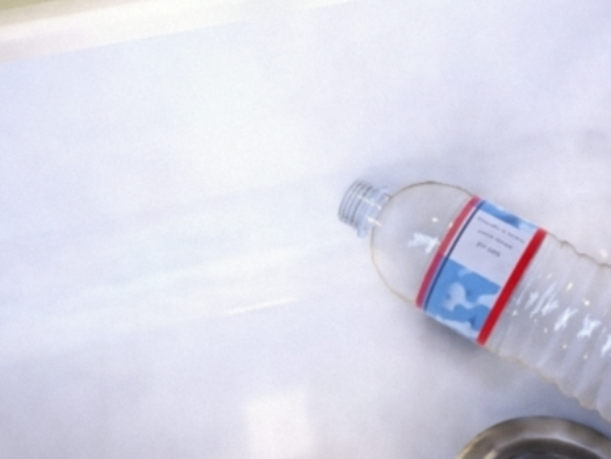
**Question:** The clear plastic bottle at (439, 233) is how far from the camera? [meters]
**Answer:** 0.30 m.

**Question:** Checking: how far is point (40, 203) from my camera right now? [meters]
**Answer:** 0.32 m.

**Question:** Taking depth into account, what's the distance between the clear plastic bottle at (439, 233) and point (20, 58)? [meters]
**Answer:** 0.20 m

